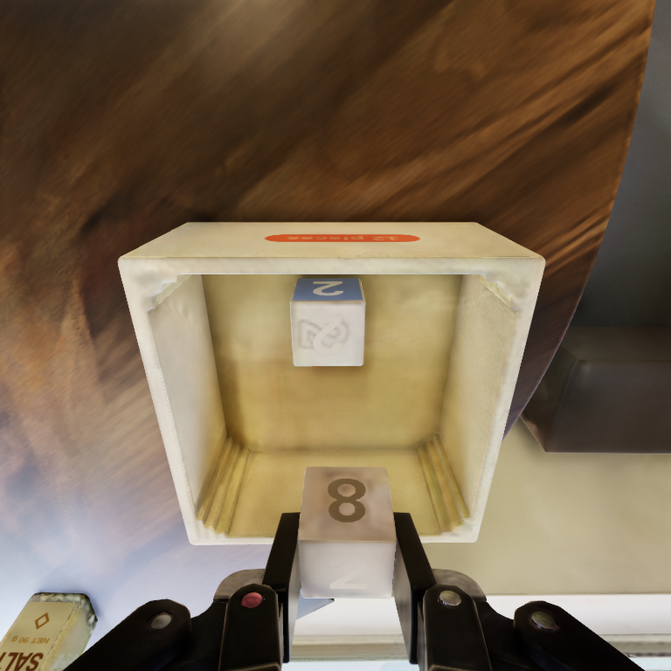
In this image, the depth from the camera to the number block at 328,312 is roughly 150 millimeters.
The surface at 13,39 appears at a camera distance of 141 millimeters.
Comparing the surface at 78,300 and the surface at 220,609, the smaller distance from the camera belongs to the surface at 220,609.
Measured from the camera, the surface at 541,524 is 790 millimeters away.
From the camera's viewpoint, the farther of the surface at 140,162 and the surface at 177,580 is the surface at 177,580.
